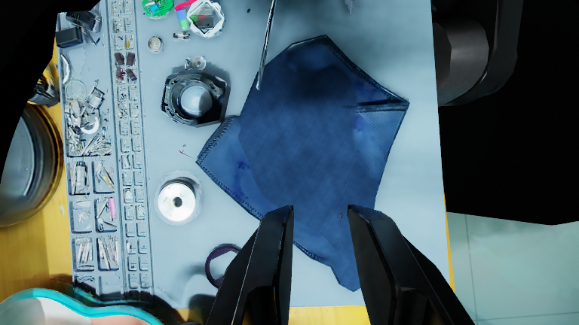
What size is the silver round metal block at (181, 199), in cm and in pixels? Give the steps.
True size ~ 3.5 cm
Edges: (156, 212), (200, 190)
Size in the image = sqrt((200 - 156)**2 + (212 - 190)**2) = 49 px
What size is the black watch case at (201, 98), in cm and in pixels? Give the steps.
True size ~ 4.7 cm
Edges: (163, 91), (227, 104)
Size in the image = sqrt((227 - 163)**2 + (104 - 91)**2) = 65 px
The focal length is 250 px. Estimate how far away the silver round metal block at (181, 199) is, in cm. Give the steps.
Depth = focal length * true size / size in the image = 250 * 3.5 / 49 = 17.9 cm
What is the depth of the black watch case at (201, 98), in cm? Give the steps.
Depth = focal length * true size / size in the image = 250 * 4.7 / 65 = 18.1 cm
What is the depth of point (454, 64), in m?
0.239
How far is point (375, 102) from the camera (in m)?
0.180
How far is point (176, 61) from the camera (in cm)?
19.1
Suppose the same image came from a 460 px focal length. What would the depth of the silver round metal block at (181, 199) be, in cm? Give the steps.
Depth = focal length * true size / size in the image = 460 * 3.5 / 49 = 32.9 cm
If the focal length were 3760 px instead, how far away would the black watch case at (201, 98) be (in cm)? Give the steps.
Depth = focal length * true size / size in the image = 3760 * 4.7 / 65 = 271.9 cm
